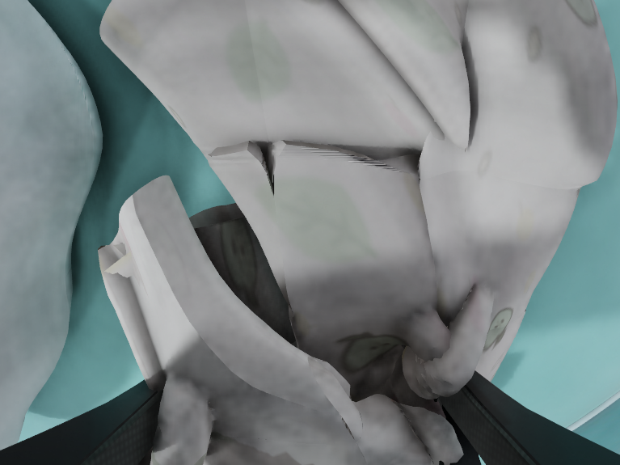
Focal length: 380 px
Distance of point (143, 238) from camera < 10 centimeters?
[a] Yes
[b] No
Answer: [a]
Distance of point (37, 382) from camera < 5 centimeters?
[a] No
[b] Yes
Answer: [a]
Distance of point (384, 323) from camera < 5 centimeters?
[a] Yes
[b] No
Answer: [b]
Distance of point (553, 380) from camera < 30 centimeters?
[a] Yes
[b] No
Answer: [a]
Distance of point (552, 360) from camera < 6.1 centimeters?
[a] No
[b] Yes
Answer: [a]
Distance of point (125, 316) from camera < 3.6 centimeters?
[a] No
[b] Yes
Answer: [a]
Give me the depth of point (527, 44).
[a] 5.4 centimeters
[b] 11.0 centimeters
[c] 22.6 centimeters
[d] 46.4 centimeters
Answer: [a]
